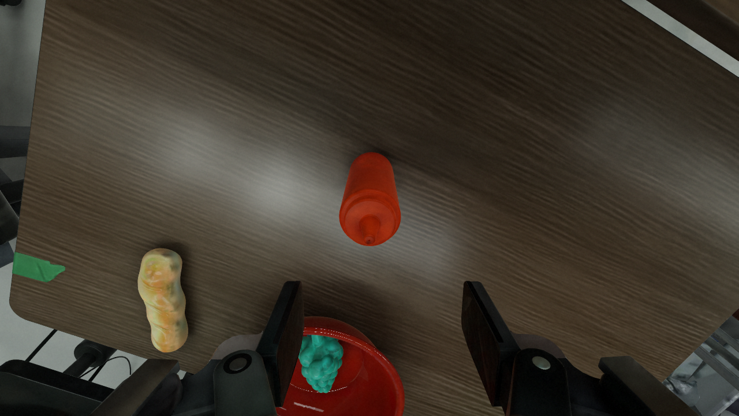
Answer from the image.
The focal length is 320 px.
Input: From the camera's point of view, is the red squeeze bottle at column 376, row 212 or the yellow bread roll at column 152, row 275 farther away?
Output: yellow bread roll
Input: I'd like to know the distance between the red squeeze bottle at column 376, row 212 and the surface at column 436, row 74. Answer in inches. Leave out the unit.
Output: 5.0
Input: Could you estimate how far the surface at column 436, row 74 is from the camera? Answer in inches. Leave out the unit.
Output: 9.1
